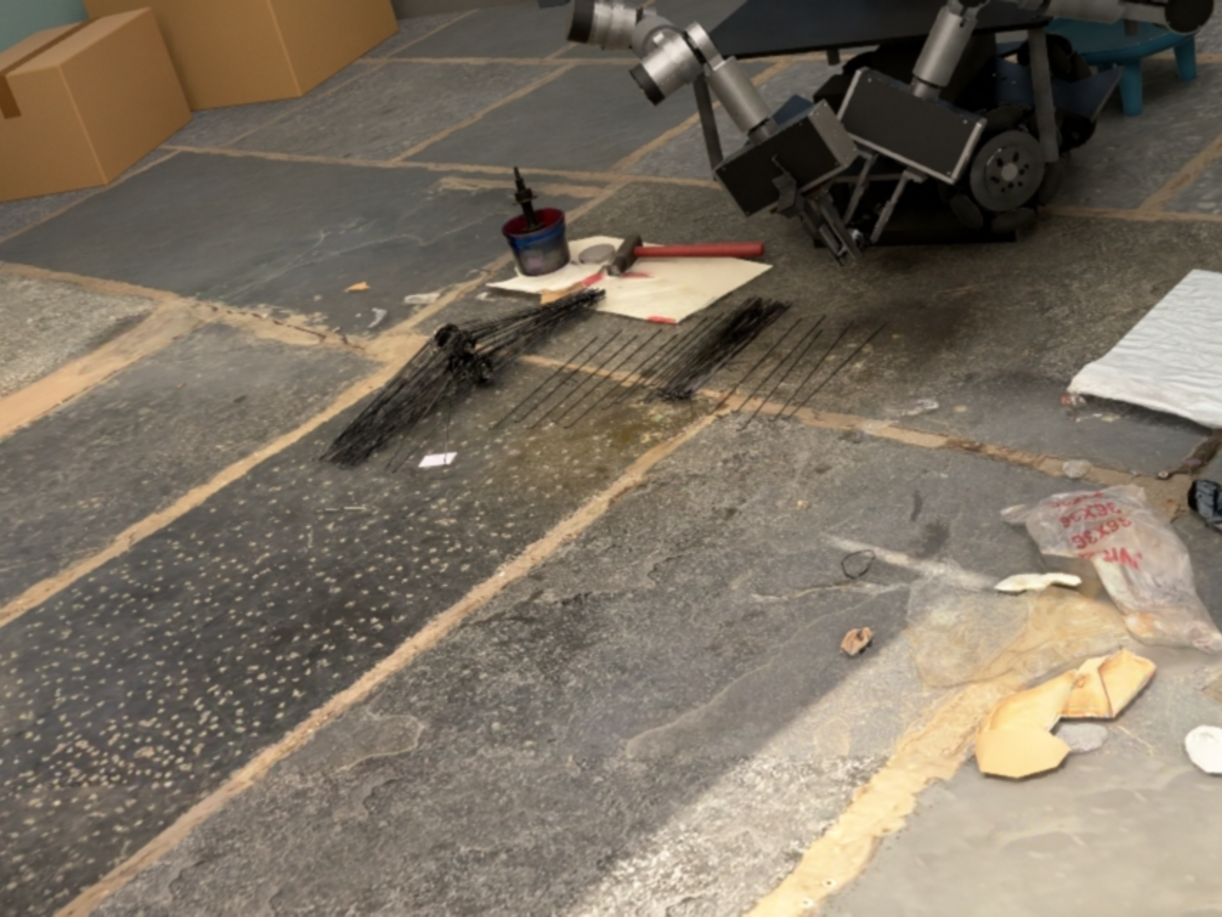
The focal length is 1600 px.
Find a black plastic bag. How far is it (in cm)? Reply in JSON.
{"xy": [1215, 509], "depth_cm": 154.8}
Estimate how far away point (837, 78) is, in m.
2.40
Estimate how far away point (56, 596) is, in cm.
205.3
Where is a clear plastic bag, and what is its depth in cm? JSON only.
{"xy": [1149, 588], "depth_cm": 144.8}
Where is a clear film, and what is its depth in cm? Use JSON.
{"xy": [954, 645], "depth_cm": 148.2}
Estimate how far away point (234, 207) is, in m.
3.35
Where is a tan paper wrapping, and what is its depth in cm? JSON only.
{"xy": [1083, 692], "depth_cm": 136.2}
